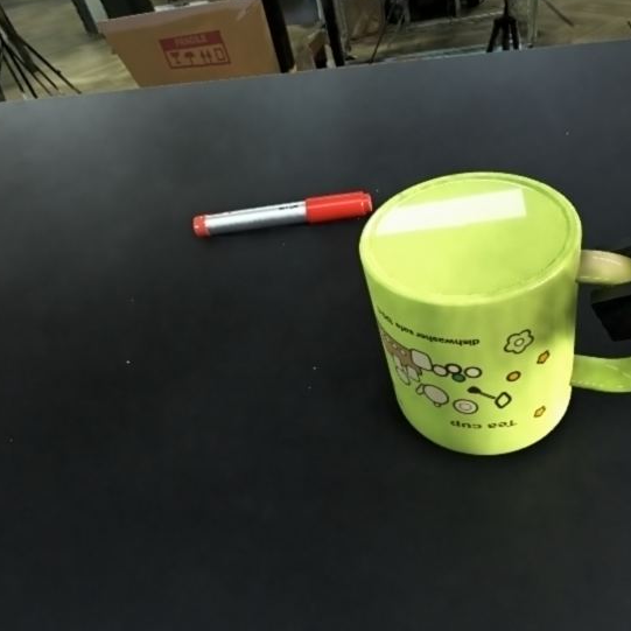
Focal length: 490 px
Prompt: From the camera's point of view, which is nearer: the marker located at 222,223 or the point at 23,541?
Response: The point at 23,541.

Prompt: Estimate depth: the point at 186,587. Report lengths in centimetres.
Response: 21.8 cm.

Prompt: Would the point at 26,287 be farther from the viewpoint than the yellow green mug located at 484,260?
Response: Yes.

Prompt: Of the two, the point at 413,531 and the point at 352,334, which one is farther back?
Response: The point at 352,334.

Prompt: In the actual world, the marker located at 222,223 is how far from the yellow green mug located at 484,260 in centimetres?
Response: 25.6 cm.

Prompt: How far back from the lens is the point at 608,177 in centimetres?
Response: 33.7 cm.

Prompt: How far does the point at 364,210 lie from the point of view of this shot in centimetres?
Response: 36.1 cm.

